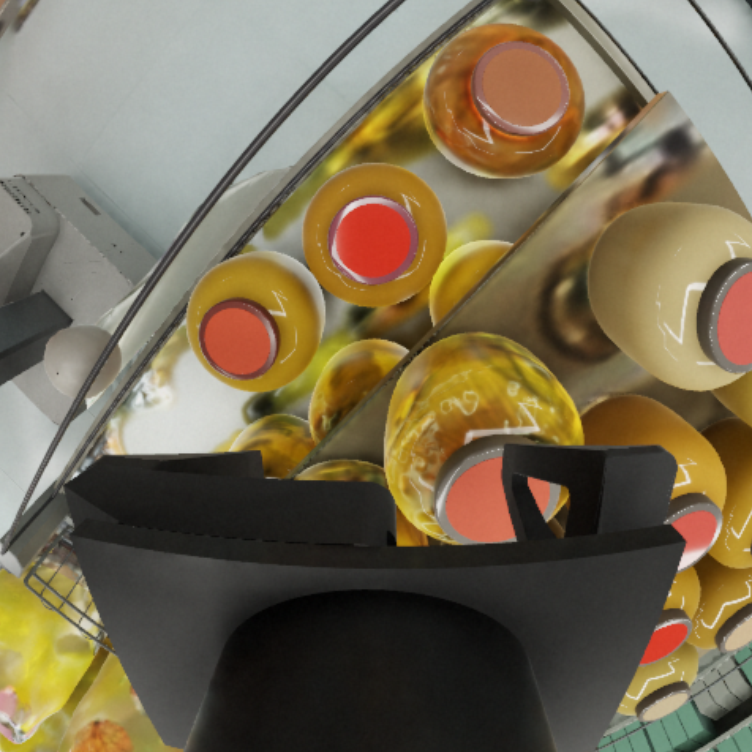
The jar at 721,313 lies ahead of the gripper tips, along the gripper axis, by 6cm.
For the fingers to line up with the point at 522,190, the hand should shift 14cm right.
Relative to the fingertips, the closer of the point at 703,610 and the point at 676,259 is the point at 676,259.
The jar at 721,313 lies to the gripper's right.
Moving straight along its axis, the tool tip reaches the level of the point at 522,190 after 33cm.
